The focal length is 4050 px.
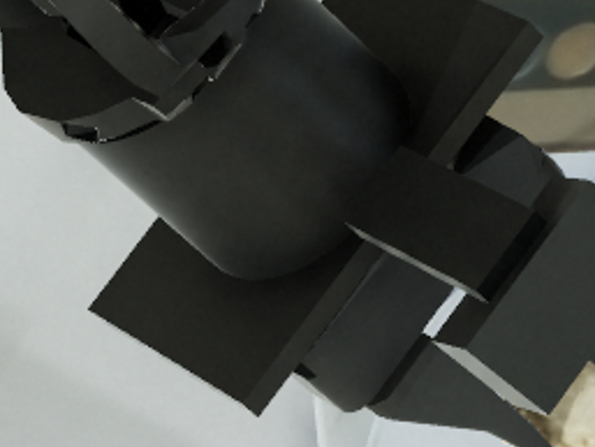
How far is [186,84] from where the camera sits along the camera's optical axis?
81.2cm

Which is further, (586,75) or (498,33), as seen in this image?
(586,75)

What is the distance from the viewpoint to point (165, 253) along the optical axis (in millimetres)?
895

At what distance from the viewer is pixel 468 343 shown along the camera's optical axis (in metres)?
0.80

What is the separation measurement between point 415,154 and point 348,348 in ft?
0.16

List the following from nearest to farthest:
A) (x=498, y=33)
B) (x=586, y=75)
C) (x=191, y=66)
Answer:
(x=191, y=66), (x=498, y=33), (x=586, y=75)

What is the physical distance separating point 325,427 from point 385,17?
142 millimetres

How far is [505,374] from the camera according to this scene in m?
0.80

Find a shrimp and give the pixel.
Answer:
(586, 434)

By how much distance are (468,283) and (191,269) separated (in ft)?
0.33

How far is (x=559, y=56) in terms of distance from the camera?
39.93 inches

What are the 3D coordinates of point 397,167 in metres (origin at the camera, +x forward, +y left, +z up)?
(0.837, -0.021, 0.011)

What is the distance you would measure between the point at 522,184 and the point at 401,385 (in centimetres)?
5.1

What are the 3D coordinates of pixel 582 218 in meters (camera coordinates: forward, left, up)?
(0.801, -0.056, 0.001)

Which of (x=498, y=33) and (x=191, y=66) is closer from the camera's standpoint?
(x=191, y=66)

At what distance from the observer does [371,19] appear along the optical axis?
2.940 feet

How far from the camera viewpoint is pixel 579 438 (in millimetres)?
932

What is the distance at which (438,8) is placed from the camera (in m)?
0.88
